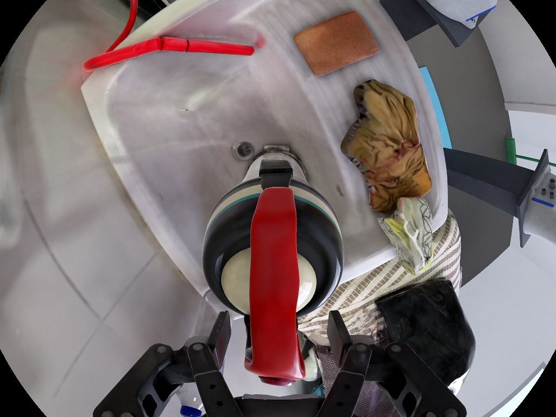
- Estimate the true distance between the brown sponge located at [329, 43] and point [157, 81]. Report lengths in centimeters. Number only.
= 29.9
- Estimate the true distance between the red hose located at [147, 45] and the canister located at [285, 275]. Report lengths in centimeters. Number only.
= 31.1
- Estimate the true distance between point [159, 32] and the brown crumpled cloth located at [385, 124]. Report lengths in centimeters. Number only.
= 33.5
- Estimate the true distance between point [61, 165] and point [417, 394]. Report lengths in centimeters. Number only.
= 36.6
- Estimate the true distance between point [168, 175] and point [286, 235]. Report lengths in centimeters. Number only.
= 28.6
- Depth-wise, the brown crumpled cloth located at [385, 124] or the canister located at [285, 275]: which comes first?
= canister
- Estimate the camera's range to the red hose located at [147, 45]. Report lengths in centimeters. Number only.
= 18.3
